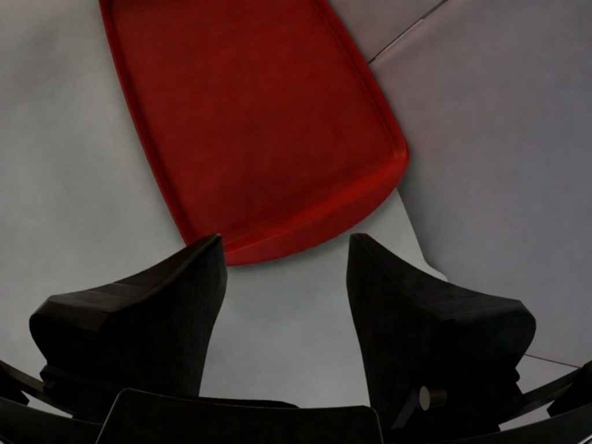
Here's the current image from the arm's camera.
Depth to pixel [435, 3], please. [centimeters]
18.3
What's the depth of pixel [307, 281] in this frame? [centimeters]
27.4
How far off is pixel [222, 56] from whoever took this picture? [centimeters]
25.1
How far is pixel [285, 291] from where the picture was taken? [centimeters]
26.7
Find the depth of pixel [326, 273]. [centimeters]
28.2
